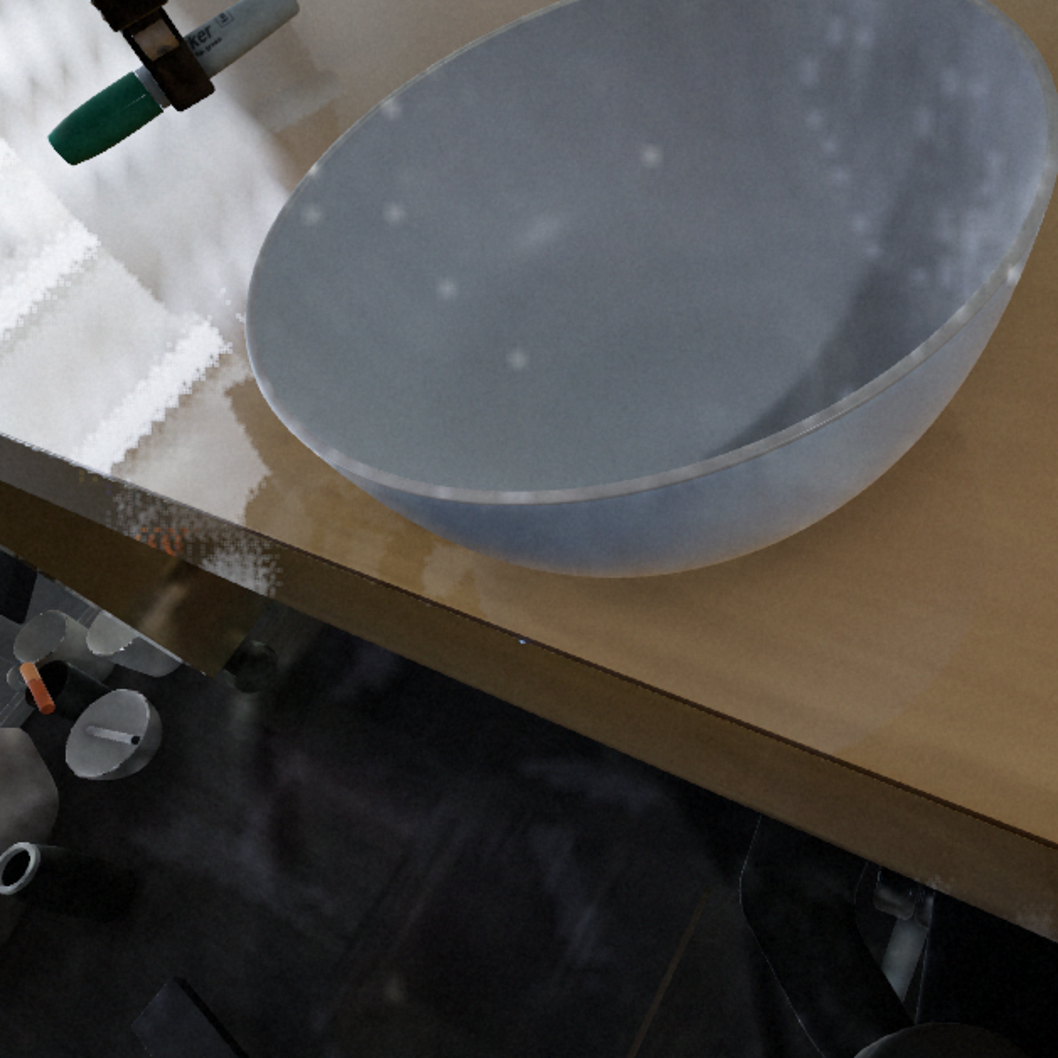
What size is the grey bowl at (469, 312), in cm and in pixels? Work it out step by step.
True size ≈ 17.0 cm
Opposite edges: (310, 449), (1052, 78)
Size in the image = √((1052 − 310)² + (449 − 78)²) = 830 px
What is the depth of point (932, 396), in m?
0.15
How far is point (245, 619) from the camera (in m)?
1.17
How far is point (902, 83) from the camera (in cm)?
20.7
